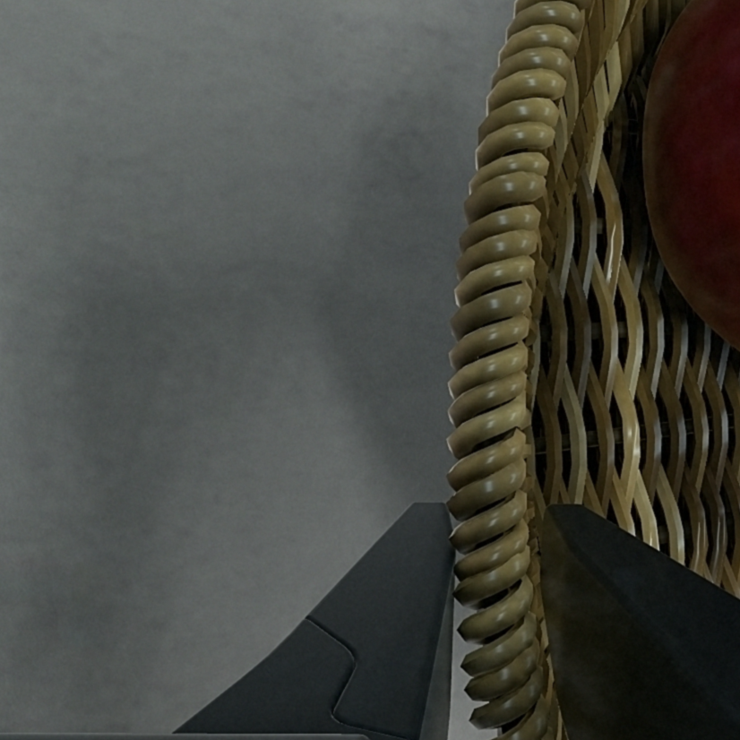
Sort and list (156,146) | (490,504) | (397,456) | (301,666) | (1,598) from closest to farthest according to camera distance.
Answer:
(301,666), (490,504), (1,598), (156,146), (397,456)

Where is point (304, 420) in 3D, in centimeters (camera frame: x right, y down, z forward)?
(-1.5, 1.2, 22.4)

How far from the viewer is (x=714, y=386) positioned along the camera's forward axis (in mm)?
159

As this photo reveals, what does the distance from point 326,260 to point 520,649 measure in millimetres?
154

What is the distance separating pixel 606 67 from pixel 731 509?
0.247ft

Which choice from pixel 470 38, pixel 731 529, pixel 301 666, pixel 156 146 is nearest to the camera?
pixel 301 666

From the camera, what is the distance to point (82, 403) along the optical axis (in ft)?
0.66

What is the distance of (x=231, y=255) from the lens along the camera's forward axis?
219 millimetres

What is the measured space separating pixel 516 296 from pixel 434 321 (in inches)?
6.09

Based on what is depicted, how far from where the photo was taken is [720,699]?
0.06 meters

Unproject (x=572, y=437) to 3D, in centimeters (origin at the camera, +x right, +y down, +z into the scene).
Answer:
(3.0, 1.0, 14.3)

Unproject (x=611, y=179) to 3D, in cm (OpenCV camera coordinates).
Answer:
(3.8, -3.0, 15.1)

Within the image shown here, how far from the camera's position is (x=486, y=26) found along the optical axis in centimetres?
25.9

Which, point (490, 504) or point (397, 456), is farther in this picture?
point (397, 456)

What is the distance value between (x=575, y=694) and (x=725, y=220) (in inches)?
2.52

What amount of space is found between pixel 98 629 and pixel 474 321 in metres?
0.14

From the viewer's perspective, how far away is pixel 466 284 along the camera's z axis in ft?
0.29

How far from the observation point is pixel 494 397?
8.7 cm

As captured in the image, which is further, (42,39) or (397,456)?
(397,456)

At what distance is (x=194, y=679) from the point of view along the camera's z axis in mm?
208

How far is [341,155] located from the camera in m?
0.23

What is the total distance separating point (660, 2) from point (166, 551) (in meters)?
0.14

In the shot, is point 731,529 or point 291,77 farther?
point 291,77
